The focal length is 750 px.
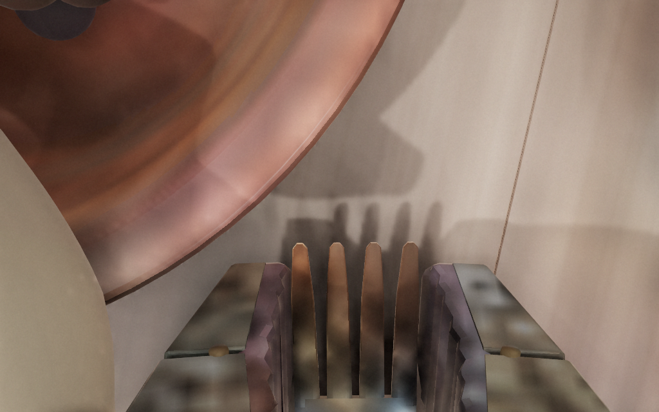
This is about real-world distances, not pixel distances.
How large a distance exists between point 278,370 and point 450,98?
7.3cm

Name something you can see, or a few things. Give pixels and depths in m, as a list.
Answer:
- metal utensil [405,391]: 0.163 m

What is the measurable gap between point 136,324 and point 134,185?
0.233ft

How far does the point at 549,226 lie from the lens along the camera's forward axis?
171 mm

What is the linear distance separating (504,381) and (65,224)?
6.7 cm

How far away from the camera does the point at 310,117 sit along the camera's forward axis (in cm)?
10.2

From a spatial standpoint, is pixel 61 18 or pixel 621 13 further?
pixel 621 13

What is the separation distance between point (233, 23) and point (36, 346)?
100mm

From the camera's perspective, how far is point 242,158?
0.337 feet

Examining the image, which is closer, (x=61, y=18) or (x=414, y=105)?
(x=61, y=18)

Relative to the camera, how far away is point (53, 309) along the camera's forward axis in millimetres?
66

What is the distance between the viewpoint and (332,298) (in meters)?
0.150

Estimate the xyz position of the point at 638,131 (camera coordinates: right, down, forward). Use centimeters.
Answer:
(7.0, -1.7, 17.0)

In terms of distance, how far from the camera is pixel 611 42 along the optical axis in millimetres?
168

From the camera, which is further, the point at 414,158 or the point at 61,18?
the point at 414,158

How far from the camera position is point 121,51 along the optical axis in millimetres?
161

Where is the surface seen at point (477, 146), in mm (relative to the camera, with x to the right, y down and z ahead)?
(33, -13, 170)

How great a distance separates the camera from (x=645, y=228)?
171 mm
